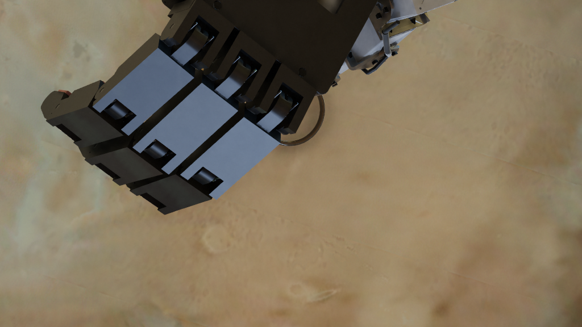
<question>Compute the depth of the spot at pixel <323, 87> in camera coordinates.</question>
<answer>Around 132cm.</answer>
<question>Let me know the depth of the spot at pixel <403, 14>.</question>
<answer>About 136cm from the camera.</answer>
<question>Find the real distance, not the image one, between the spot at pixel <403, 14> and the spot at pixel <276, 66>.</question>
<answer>Roughly 10cm.</answer>
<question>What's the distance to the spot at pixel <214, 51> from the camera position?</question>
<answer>The depth is 128cm.</answer>
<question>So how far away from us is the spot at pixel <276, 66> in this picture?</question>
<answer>Maybe 131cm.</answer>
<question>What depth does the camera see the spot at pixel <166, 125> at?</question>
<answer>Approximately 131cm.</answer>
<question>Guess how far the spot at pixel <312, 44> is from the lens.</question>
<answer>Estimated at 132cm.</answer>
